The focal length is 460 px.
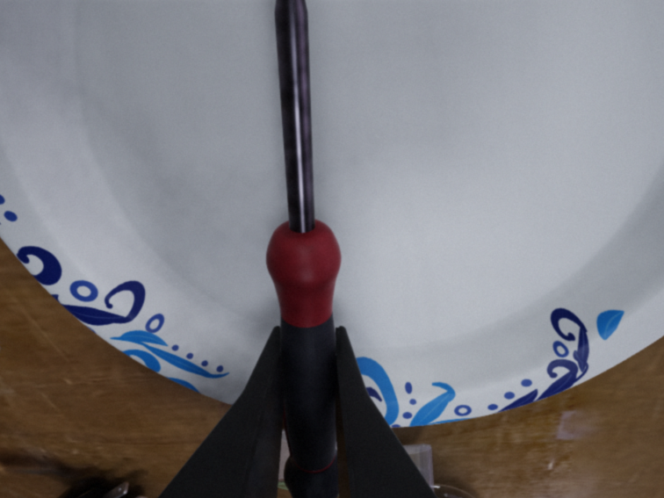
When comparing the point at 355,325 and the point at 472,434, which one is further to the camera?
the point at 472,434

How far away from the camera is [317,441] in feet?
0.473

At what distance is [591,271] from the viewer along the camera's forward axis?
0.167 metres

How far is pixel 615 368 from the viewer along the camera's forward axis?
0.201 meters

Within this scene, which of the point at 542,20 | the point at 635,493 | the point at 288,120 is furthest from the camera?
the point at 635,493

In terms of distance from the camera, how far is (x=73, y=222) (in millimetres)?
155

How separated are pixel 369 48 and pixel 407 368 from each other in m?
0.129

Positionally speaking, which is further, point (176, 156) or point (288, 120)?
point (176, 156)

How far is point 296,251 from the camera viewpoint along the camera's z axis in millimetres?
106

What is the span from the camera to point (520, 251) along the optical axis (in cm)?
16.6

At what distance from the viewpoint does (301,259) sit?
10.6 cm

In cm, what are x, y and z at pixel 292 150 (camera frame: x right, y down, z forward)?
(-0.9, -2.1, 9.7)

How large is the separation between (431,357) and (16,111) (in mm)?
171

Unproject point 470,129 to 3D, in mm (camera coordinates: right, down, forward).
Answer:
(43, -37, 141)

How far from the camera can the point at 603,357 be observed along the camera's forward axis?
0.170 m

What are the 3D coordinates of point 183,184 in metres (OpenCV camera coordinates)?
(-0.051, -0.022, 0.157)

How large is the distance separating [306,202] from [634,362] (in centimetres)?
17.7

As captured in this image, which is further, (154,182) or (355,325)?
(355,325)

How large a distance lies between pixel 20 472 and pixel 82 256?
21.0 centimetres

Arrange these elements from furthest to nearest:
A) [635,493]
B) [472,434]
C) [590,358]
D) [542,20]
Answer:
[635,493] > [472,434] > [590,358] > [542,20]

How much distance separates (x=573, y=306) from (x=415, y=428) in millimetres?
106

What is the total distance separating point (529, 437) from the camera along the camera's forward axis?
23.4cm

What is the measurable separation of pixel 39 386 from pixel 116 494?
0.079 metres
